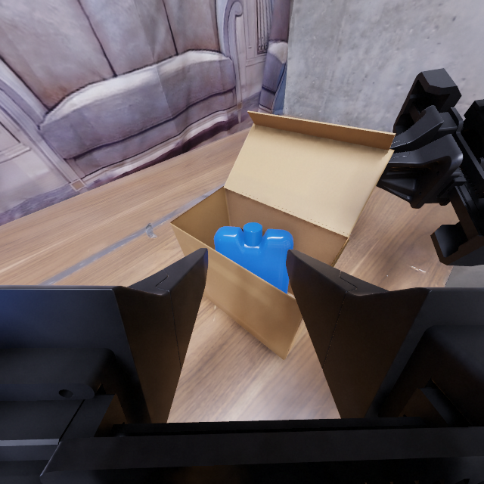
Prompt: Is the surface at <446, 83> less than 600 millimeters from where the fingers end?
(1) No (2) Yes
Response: (2) Yes

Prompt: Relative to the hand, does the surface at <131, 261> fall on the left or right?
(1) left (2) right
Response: (1) left

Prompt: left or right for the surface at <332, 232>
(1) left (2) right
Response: (2) right

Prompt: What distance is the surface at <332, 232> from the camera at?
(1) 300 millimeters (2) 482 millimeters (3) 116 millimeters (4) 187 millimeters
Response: (4) 187 millimeters

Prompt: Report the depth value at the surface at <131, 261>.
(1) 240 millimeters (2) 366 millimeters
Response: (2) 366 millimeters

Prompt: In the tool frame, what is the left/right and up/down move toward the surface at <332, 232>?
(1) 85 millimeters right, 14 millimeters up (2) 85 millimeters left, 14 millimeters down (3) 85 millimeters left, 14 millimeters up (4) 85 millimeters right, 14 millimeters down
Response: (4) 85 millimeters right, 14 millimeters down

